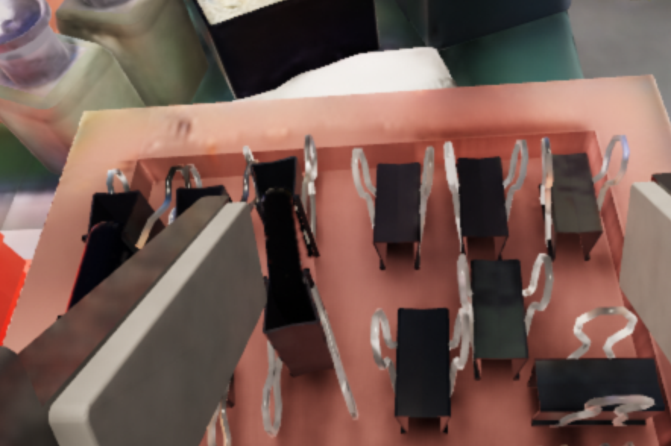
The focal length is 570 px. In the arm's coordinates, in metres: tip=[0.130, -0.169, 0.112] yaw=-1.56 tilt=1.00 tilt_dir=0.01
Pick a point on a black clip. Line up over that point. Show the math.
Black clip: at (301, 187)
Spot straight below the gripper: (441, 397)
Offset right in the image ≈ -0.042 m
Offset up in the image ≈ 0.067 m
Image right, in the arm's axes = (cos(yaw), sin(yaw)) = (cos(-1.56), sin(-1.56)) = (0.011, -1.000)
Image up, in the arm's axes = (-sin(yaw), cos(yaw)) = (1.000, 0.011)
Move = offset right × image right + offset up × image up = -0.042 × (0.011, -1.000) + 0.067 × (1.000, 0.011) = (0.067, 0.043) m
Goal = tip + move = (0.130, -0.169) + (0.067, 0.043) = (0.197, -0.126) m
Length of the move = √(0.067² + 0.043²) = 0.080 m
Lined up to begin with (within 0.02 m)? 0.080 ≥ 0.02, so no
